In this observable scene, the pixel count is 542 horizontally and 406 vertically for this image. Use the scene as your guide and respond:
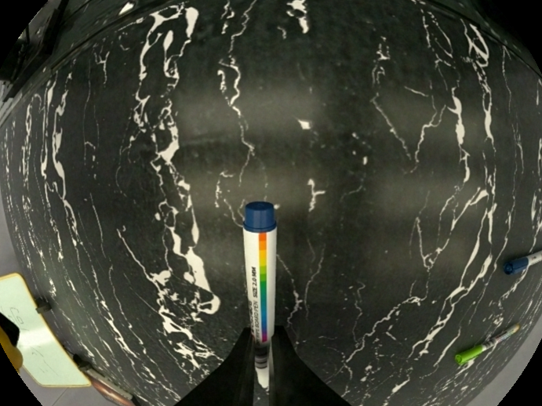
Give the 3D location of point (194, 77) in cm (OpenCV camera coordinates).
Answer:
(-4.1, -6.9, 9.4)

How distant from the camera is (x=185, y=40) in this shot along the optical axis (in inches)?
3.49

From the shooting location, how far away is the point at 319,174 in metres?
0.099

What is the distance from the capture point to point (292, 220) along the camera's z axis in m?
0.106

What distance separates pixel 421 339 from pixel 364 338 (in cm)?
6.2

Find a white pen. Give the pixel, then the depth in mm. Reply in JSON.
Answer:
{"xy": [254, 225], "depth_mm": 61}

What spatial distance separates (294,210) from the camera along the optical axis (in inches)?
4.11

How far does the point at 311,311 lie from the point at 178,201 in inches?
4.11

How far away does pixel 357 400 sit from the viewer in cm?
14.5

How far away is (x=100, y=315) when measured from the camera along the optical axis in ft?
0.509

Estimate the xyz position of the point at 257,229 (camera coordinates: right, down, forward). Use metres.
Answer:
(-0.004, 0.008, 0.061)

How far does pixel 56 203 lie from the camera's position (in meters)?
0.128

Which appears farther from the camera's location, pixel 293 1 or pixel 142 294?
pixel 142 294

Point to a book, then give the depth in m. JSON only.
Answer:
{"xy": [126, 393], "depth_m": 0.218}

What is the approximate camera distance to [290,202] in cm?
10.4

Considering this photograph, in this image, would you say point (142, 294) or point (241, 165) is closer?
point (241, 165)

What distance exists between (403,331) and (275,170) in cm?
15.2

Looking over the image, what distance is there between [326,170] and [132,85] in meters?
0.129

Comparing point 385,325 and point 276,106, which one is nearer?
point 276,106
